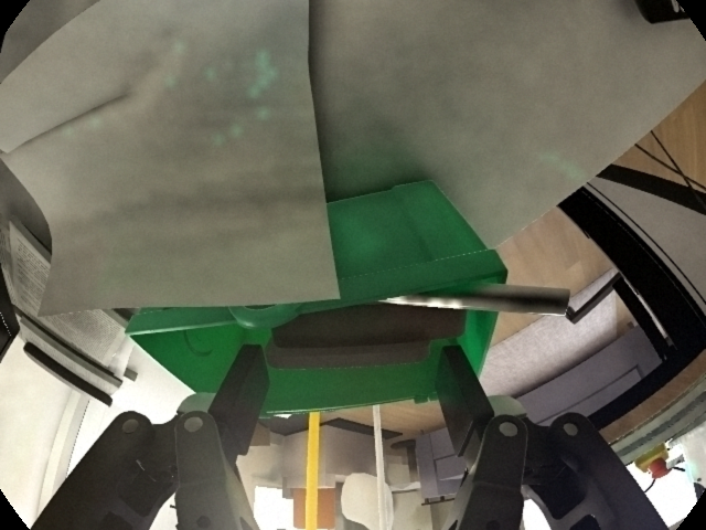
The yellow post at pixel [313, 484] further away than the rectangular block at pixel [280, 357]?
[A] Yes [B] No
A
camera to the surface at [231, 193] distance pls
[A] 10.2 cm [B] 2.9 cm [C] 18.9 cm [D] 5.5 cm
A
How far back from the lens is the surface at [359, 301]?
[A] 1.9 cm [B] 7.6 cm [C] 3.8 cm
B
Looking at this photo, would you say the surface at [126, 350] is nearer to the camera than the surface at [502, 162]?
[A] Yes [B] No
B
